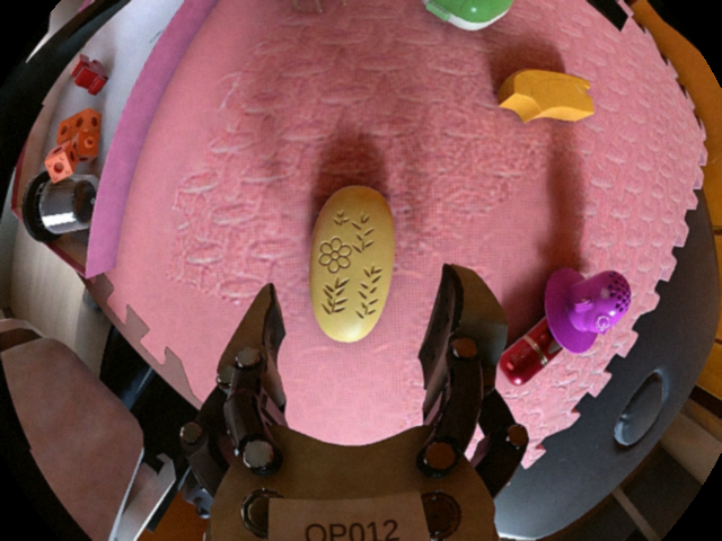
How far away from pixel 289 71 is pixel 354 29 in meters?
0.051

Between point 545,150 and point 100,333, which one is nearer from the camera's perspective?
point 545,150

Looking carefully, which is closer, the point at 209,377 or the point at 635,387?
the point at 209,377

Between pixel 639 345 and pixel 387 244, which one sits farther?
pixel 639 345

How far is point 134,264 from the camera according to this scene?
0.506ft

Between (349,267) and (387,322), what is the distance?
50 mm

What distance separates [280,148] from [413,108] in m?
0.080

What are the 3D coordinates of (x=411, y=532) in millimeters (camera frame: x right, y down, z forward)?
(11, 58, 42)

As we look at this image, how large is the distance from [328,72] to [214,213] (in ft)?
0.357

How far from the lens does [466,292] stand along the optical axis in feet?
0.278

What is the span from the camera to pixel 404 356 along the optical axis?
0.164 m

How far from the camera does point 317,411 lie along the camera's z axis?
17.1 cm

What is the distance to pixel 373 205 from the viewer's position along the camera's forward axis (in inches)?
5.07

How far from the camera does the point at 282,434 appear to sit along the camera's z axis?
0.062 meters

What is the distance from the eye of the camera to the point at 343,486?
0.052 meters

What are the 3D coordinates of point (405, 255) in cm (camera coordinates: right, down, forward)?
(2.5, -0.9, 15.4)

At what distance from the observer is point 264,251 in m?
0.154
